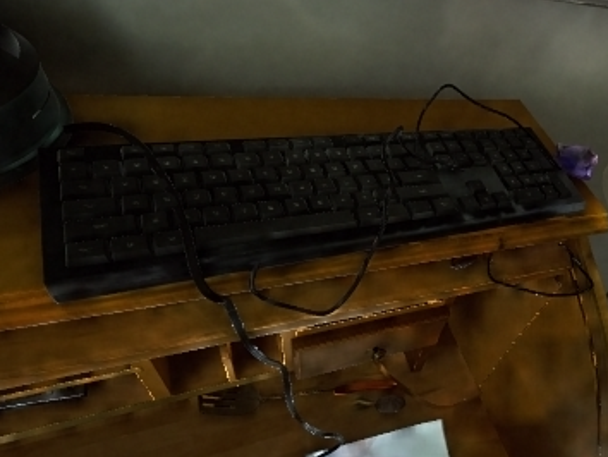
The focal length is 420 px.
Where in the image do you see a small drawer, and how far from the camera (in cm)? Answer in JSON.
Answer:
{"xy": [335, 341], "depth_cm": 51.5}

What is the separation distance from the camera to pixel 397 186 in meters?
0.392

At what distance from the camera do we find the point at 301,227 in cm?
35.3

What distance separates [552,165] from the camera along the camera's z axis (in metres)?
0.433

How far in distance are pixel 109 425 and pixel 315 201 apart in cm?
52.9

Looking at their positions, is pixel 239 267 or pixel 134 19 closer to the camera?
pixel 239 267

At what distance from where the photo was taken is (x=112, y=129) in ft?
1.386

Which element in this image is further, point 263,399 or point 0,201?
point 263,399

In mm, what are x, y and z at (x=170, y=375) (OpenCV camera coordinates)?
(-145, 189, 574)

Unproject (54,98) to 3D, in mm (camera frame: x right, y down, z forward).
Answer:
(-175, -90, 448)

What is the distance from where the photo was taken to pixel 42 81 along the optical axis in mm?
430

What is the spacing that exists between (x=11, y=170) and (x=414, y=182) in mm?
299

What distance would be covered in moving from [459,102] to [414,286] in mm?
267

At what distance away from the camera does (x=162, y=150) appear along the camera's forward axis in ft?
1.322

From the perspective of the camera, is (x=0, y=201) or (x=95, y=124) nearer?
(x=0, y=201)

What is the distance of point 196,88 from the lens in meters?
0.556

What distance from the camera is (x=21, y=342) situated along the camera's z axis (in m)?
0.370

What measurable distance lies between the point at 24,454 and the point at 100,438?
0.083m
